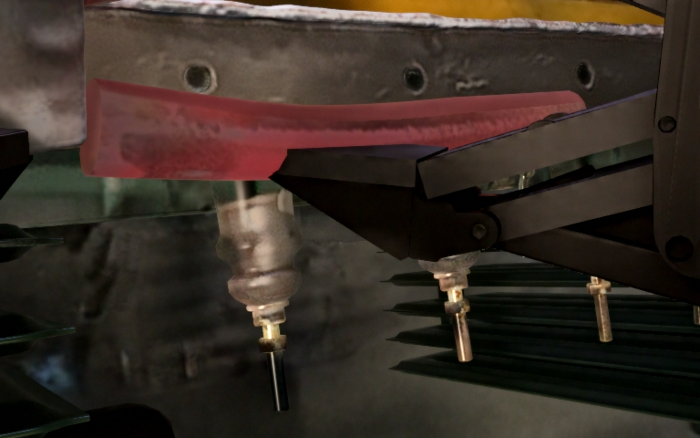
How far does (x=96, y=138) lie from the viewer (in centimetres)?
16.7

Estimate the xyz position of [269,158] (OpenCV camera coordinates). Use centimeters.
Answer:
(-1.8, -1.4, 18.6)

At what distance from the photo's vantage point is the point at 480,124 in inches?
8.47

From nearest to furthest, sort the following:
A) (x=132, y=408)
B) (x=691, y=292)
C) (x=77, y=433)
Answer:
1. (x=691, y=292)
2. (x=77, y=433)
3. (x=132, y=408)

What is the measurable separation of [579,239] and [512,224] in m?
0.014

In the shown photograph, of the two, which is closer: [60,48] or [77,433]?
[60,48]

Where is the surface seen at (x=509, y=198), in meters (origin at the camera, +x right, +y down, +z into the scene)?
(0.035, -0.004, 0.180)

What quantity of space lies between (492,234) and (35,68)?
9.8cm

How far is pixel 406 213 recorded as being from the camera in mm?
180

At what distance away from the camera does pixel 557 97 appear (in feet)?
0.767

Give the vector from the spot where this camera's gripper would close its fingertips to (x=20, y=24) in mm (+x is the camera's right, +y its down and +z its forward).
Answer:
(11, -2, 2)

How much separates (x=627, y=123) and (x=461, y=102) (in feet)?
0.207

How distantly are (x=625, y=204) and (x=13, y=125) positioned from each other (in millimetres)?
123

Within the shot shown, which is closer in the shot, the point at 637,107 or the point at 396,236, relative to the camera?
the point at 637,107

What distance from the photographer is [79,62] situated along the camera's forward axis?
0.539ft

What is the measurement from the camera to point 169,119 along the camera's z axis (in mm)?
172

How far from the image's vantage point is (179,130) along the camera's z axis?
0.172 meters

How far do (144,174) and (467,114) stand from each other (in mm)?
86

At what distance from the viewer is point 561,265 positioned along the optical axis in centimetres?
17.4

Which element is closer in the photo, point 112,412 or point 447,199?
point 447,199

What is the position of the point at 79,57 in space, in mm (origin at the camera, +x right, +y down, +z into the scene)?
(-54, -32, 164)

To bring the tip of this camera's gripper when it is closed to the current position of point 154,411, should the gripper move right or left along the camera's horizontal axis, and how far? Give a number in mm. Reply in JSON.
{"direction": "left", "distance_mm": 186}

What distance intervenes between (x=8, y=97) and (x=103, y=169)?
0.074ft

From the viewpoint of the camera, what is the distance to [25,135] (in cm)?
15.6

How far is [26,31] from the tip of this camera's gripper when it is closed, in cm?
1.2

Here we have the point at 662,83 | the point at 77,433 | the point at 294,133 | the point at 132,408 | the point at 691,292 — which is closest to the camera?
the point at 662,83
